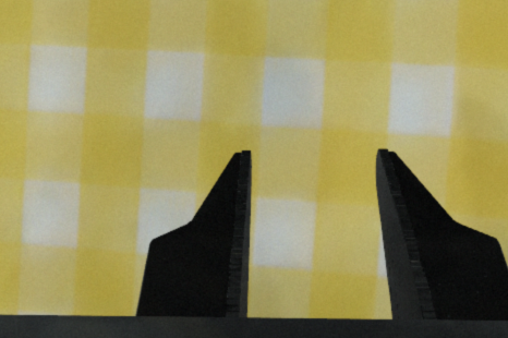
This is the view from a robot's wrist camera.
For alignment with the surface at x=275, y=238, what lateral step should the arm take in millimeters?
Approximately 8 millimetres left.
How much more forward travel do the fingers need to be level with the surface at x=275, y=238 in millimeters?
Roughly 134 millimetres.
